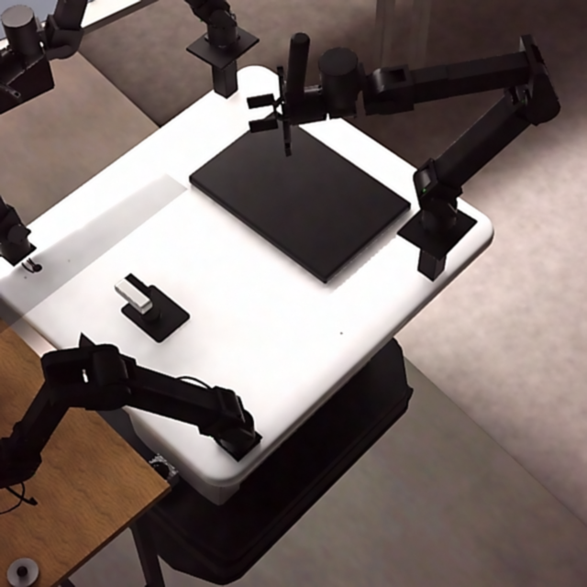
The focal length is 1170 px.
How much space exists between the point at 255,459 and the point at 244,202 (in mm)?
558

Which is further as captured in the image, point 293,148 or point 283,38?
point 283,38

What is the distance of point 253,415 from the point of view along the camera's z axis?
81.91 inches

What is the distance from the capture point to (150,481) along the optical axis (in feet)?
6.70

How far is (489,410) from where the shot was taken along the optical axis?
291.5 centimetres

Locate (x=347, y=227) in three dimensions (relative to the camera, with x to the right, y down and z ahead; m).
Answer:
(0.106, -0.129, 2.300)

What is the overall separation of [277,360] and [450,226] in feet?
1.32

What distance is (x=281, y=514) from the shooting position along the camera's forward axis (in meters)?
2.63

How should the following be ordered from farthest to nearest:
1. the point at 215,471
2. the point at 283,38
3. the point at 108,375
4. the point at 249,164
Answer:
1. the point at 283,38
2. the point at 249,164
3. the point at 215,471
4. the point at 108,375

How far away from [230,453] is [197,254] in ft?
1.48

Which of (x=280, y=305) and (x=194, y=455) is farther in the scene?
(x=280, y=305)

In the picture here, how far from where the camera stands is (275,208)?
232.7cm

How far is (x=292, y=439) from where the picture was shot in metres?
2.73

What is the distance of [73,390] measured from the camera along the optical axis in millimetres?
1698

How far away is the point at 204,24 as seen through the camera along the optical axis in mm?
3745

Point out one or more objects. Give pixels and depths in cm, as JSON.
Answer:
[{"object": "laptop", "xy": [277, 191], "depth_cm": 235.3}, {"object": "dish", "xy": [31, 575], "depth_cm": 193.7}]

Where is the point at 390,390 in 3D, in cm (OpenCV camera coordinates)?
(23.3, 23.3, 280.6)

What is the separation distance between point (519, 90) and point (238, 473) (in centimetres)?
80.2
